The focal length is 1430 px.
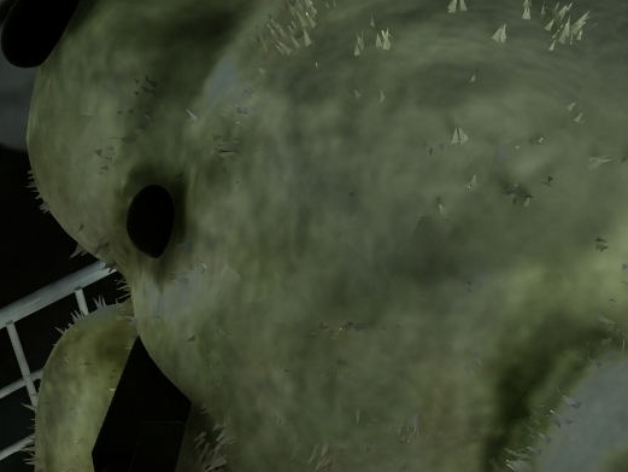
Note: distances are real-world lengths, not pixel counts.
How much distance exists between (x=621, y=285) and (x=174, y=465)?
38 millimetres

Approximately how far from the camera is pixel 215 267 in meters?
0.117

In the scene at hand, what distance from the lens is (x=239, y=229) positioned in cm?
11.6

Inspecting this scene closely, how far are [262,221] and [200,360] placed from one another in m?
0.014

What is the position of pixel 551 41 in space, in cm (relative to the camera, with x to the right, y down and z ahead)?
(1.9, -1.6, 11.6)

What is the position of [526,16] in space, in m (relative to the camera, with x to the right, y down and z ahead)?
(0.017, -0.018, 0.117)

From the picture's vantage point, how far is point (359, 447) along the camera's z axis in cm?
11.2

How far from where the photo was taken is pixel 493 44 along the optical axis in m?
0.114

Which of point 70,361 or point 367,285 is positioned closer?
point 367,285

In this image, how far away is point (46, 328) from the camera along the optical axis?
2.383 feet

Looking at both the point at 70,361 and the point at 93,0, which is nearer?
the point at 93,0

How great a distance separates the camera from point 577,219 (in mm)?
109

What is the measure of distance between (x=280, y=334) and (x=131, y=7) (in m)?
0.034

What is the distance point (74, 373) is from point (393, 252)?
0.067 meters

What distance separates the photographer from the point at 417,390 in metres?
0.109

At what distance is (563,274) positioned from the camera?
0.356 ft

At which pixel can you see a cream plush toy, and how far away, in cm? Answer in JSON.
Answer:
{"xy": [485, 123], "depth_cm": 11.0}
